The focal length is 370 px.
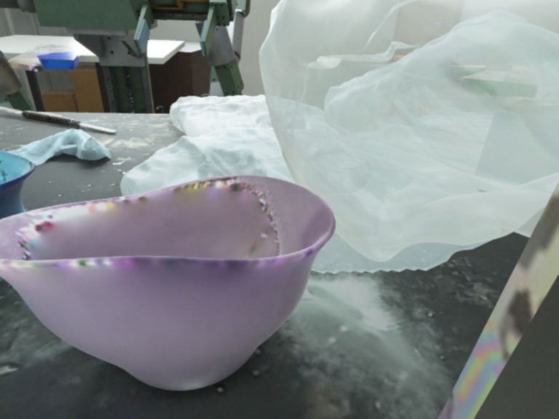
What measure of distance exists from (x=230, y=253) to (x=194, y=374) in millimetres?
75

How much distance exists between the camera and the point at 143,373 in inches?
5.51

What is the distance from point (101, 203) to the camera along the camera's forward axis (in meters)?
0.176

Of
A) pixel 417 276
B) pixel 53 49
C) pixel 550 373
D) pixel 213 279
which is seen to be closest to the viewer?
pixel 550 373

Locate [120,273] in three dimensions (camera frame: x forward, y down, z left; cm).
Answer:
(10.3, 1.8, 4.5)

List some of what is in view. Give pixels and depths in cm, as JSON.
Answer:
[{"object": "knife", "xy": [38, 115], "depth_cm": 46.4}, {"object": "purple bowl", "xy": [153, 264], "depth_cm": 10.2}]

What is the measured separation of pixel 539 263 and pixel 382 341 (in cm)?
12.4

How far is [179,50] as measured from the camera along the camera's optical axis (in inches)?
87.37

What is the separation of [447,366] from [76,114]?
52.9cm

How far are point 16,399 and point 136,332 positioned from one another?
0.080 m

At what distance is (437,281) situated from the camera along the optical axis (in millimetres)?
227

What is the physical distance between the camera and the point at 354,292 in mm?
214

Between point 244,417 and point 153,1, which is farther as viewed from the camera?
point 153,1

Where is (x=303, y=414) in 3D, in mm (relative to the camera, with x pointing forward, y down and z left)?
(150, 83, -10)

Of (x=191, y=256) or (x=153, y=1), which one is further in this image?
(x=153, y=1)

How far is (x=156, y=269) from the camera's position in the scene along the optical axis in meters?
0.104

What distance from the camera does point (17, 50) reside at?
5.628 ft

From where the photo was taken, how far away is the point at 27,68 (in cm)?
140.1
